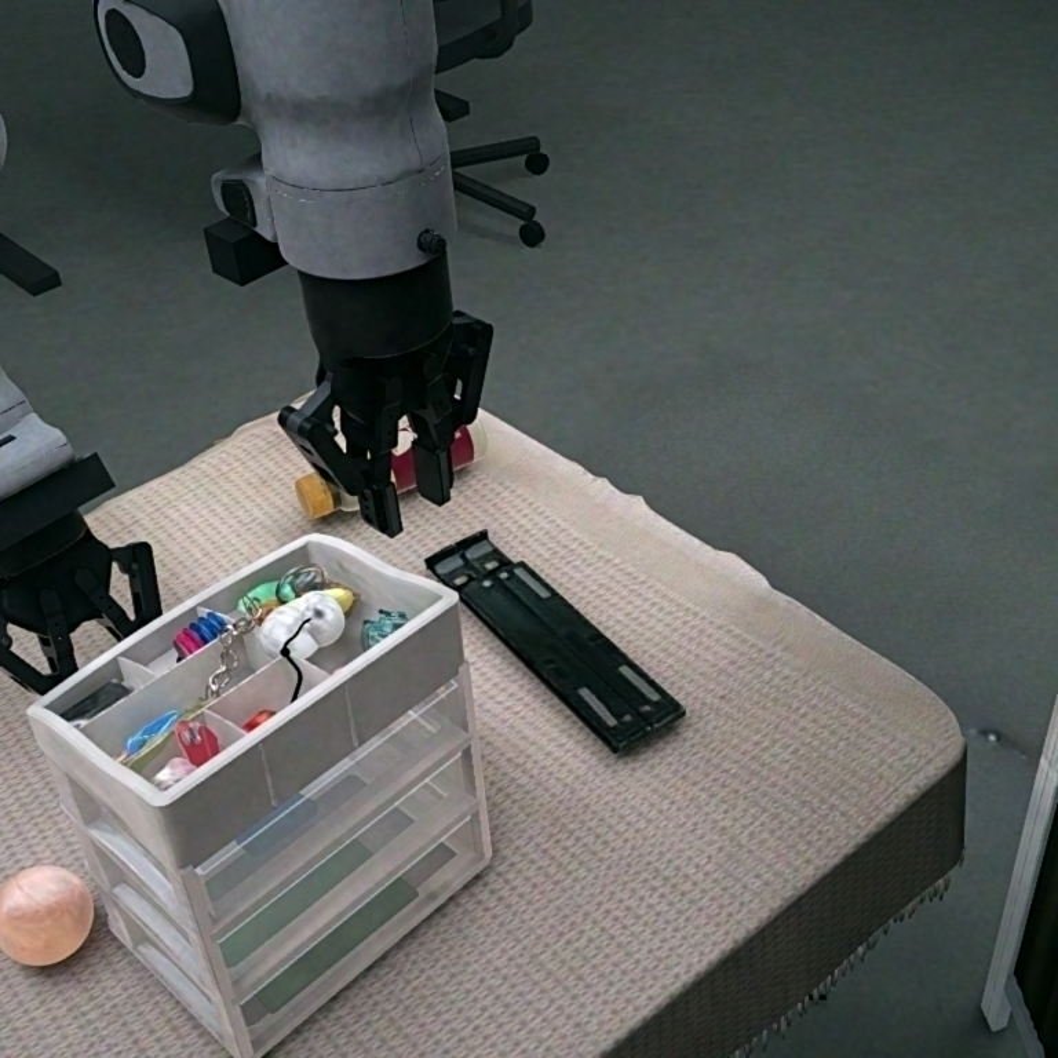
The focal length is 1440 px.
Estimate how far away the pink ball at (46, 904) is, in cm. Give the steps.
Actual size ≈ 6.1 cm
Opposite edges: (46, 865), (46, 964)
Size in the image = 964 - 865 = 99 px
Distance = focal length · actual size / size in the image = 1440 · 6.1 / 99 = 88.7 cm
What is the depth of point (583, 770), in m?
1.05
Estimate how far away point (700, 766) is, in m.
1.04
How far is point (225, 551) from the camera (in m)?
1.26
